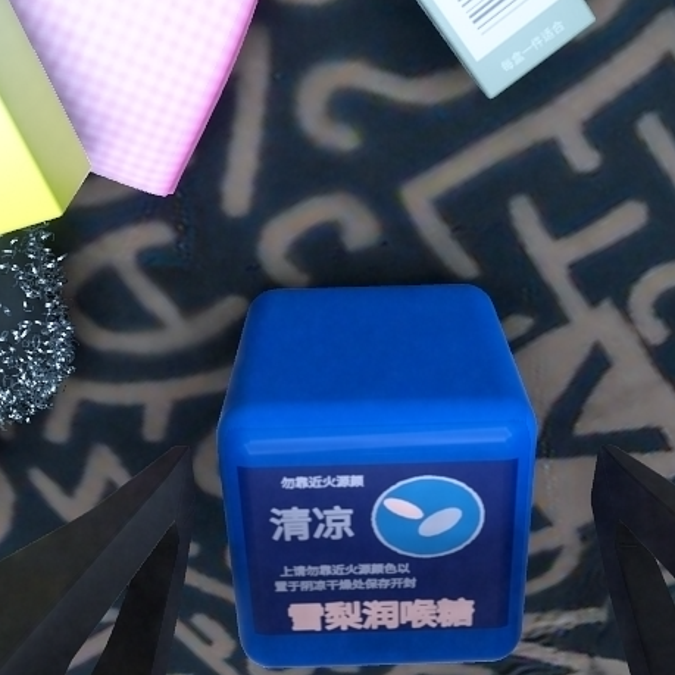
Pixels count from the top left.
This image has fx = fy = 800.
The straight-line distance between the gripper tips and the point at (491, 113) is 7.4 centimetres.
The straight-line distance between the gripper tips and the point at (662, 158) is 8.5 centimetres.
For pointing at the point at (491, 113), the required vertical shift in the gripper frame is up.
